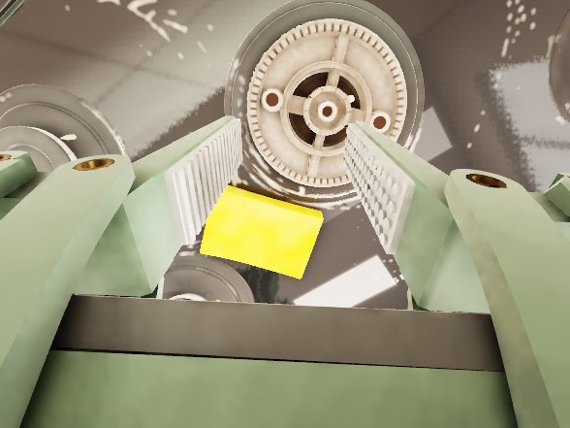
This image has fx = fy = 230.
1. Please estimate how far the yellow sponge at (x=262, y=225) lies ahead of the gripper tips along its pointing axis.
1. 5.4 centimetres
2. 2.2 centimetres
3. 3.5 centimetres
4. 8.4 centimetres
4
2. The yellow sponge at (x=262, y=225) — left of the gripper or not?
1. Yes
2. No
1
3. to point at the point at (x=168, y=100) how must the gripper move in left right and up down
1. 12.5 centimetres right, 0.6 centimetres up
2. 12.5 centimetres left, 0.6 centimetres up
2
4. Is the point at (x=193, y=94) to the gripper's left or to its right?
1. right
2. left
2
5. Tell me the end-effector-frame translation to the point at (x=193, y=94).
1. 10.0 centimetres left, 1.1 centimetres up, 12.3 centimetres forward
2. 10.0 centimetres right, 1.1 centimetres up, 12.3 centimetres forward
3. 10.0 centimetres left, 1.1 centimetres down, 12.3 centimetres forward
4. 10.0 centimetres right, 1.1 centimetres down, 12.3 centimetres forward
1
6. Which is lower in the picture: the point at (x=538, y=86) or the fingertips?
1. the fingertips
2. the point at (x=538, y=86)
1
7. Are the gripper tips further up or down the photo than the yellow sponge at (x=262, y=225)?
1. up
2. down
1
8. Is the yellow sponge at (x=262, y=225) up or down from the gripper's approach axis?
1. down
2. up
1
